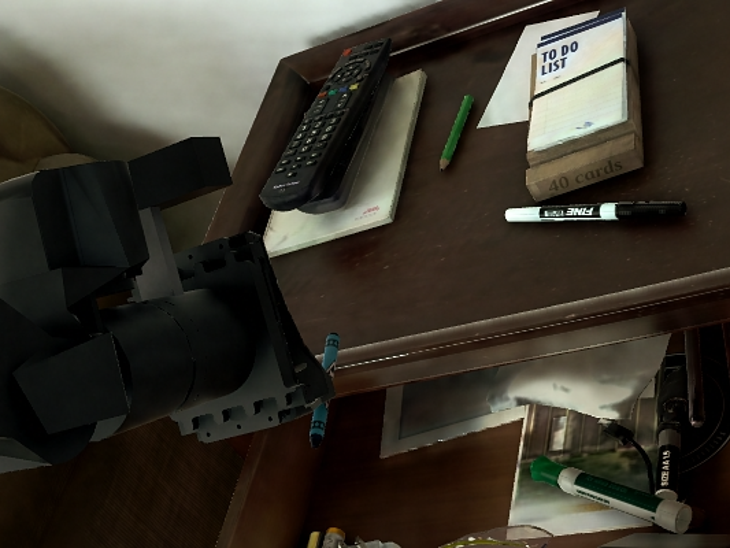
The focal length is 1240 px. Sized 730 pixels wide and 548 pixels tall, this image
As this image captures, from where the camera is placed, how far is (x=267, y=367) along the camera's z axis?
0.630 metres

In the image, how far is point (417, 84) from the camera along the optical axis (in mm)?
1061

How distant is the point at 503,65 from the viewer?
1029mm

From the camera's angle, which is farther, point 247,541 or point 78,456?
point 78,456

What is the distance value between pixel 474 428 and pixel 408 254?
136 millimetres

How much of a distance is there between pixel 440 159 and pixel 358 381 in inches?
8.89

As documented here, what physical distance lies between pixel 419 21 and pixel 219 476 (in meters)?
0.576

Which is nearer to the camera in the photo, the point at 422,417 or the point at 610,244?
the point at 610,244

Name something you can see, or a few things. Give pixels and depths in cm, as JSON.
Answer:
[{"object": "green dry erase marker", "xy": [604, 493], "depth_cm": 78.7}, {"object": "notepad", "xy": [584, 77], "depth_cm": 91.2}, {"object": "black remote control", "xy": [325, 144], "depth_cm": 97.0}]

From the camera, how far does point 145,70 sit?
1.290 metres

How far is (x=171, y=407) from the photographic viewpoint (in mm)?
580

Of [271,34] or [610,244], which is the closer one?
[610,244]

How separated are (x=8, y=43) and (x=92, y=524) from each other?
506 mm

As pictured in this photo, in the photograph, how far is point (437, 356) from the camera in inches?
30.94

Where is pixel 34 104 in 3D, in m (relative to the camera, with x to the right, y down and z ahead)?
(-0.361, -0.185, 1.362)

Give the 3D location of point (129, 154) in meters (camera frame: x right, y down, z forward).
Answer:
(-0.263, -0.134, 1.386)

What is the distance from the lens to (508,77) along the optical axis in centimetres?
100.9

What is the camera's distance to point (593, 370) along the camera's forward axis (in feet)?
2.805
